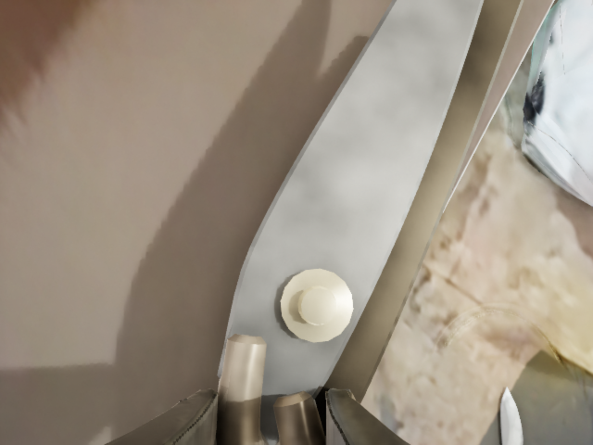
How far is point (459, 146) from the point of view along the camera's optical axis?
105 millimetres

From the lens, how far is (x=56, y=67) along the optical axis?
0.535ft

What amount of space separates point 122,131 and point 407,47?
10.1 cm

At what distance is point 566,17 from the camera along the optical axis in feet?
0.879

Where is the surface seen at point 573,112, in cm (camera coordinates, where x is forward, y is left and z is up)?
(27.6, -16.8, 6.7)

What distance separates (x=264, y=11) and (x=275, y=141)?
0.050m

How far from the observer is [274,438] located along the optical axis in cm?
9.2

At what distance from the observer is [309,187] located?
99 millimetres

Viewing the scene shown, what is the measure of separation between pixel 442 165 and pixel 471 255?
0.232 meters

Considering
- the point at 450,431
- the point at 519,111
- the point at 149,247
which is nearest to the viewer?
the point at 149,247

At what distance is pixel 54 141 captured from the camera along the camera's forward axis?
15.8 centimetres

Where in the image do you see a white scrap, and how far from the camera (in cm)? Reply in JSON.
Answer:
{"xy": [509, 435], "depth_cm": 28.7}

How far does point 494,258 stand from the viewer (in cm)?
31.5

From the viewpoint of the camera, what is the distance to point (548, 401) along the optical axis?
0.293m

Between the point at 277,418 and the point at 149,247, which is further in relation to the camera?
the point at 149,247

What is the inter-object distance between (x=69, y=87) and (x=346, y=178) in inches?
4.61

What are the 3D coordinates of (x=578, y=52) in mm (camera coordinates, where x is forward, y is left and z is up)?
(256, -159, 96)

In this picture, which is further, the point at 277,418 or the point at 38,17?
the point at 38,17
